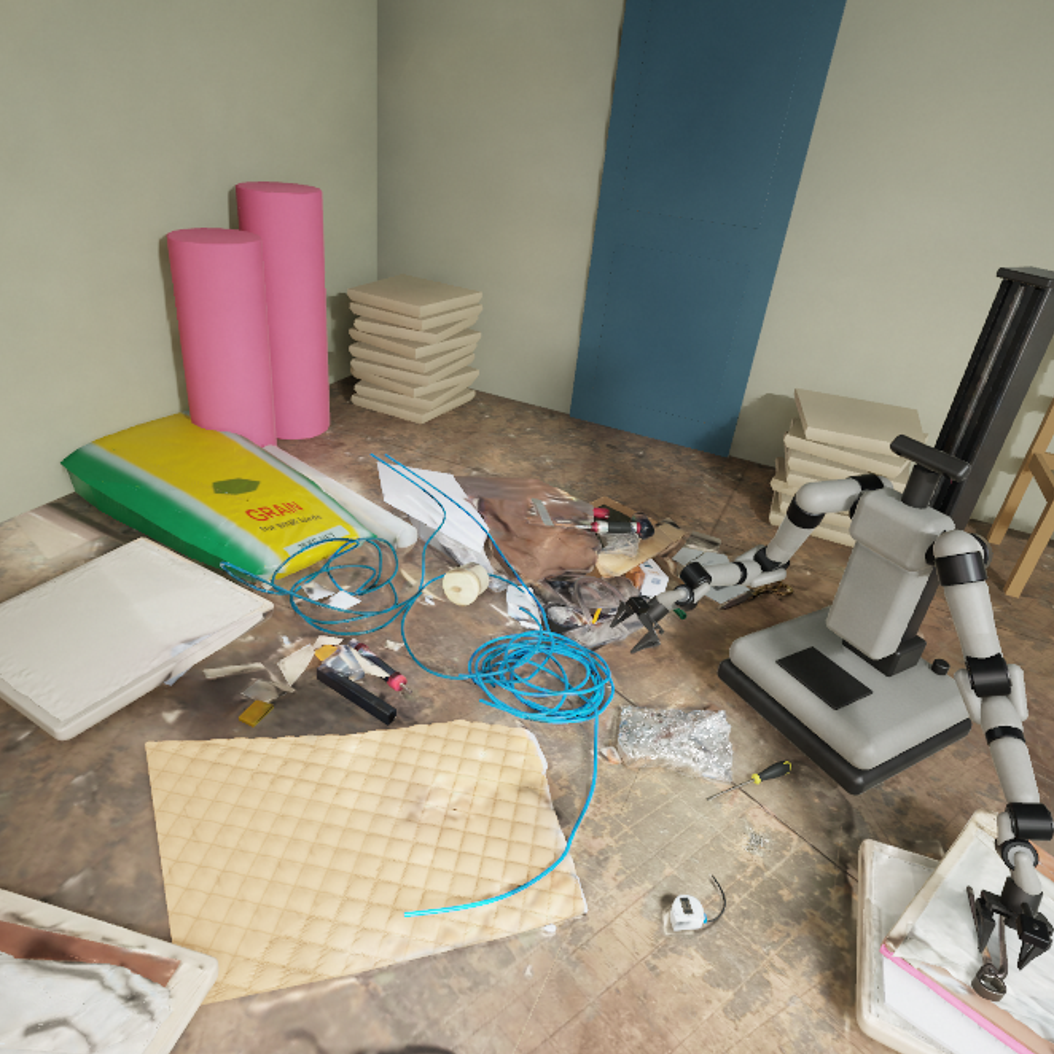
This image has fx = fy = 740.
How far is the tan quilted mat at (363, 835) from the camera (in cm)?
159.1
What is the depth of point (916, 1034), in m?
1.32
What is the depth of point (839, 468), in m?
2.84
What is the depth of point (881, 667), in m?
1.99
